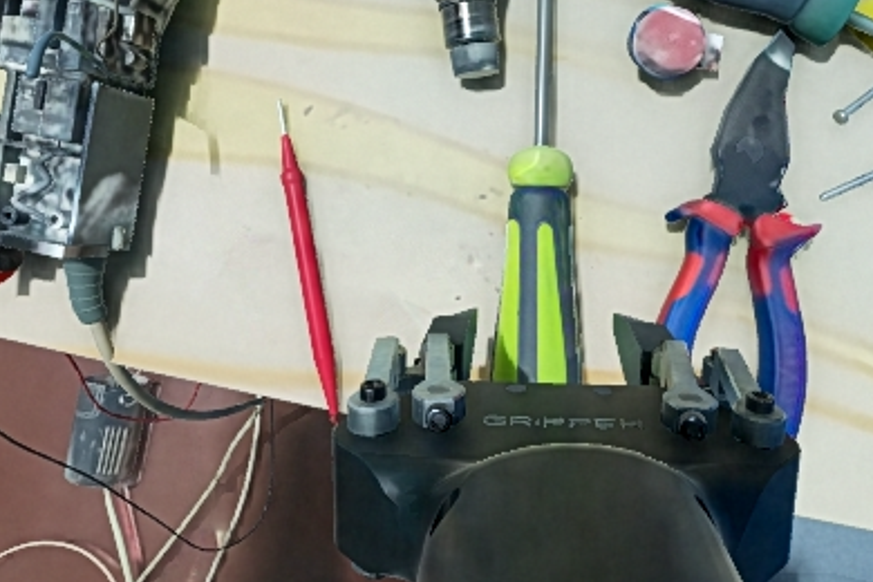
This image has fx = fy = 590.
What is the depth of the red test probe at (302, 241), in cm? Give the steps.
Real size ~ 14.0 cm
Opposite edges: (278, 98), (333, 415)
Apparent size = sqrt((333 - 278)**2 + (415 - 98)**2) = 322 px
Depth = focal length * real size / apparent size = 590 * 14.0 / 322 = 25.7 cm
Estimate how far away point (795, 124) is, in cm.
26.2
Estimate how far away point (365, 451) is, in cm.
11.0
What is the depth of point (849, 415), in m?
0.256
